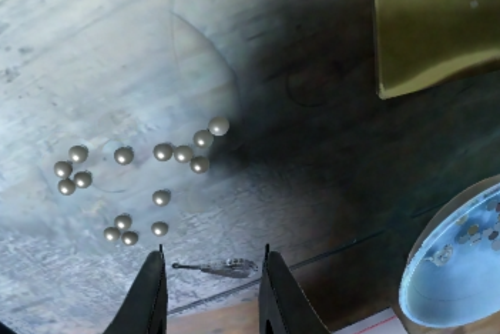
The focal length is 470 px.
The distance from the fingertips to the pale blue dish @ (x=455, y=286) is 5 inches.
